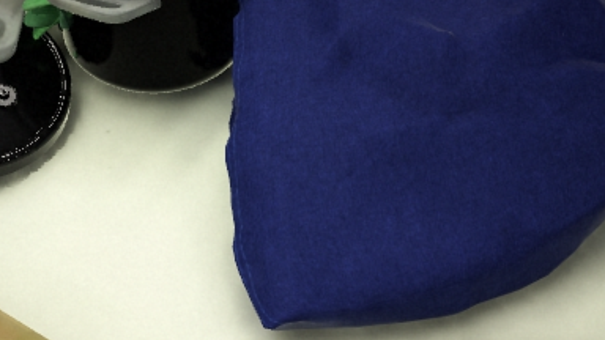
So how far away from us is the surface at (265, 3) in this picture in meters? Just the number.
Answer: 0.666
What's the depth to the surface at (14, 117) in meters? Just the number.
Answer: 0.672
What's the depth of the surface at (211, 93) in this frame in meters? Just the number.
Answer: 0.717
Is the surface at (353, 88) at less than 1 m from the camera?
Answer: yes
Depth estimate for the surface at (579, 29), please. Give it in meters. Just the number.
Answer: 0.643
